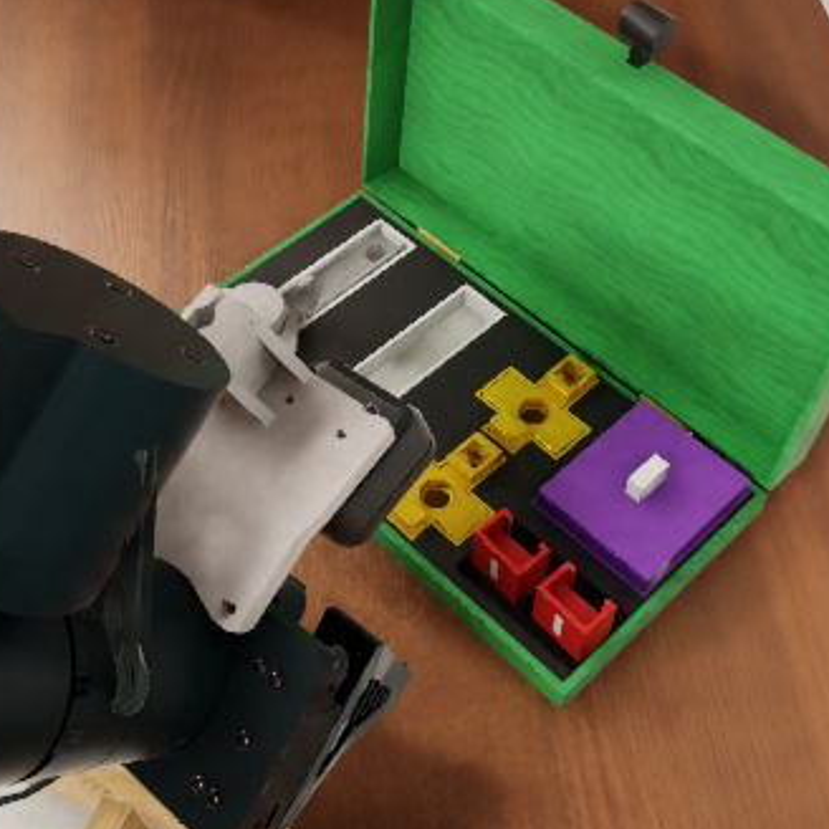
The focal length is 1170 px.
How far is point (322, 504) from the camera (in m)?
0.30
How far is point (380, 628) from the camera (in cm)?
50.5
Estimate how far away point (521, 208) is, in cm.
58.0
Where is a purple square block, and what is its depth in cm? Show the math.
Position in the image: (645, 468)
Endpoints: (593, 442), (694, 544)
Span in pixels = sqrt((694 - 593)^2 + (544 - 442)^2) = 144 px
True span ≈ 6.4 cm
Depth = focal length * true span / span in pixels = 1170 * 6.4 / 144 = 52.0 cm
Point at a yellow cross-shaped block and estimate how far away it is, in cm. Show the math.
Position in the image: (468, 511)
Endpoints: (432, 522), (495, 446)
Span in pixels = sqrt((495 - 432)^2 + (522 - 446)^2) = 99 px
True span ≈ 4.6 cm
Depth = focal length * true span / span in pixels = 1170 * 4.6 / 99 = 54.4 cm
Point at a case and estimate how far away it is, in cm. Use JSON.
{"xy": [466, 147], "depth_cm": 58.6}
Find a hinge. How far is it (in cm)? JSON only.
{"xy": [314, 299], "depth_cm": 59.2}
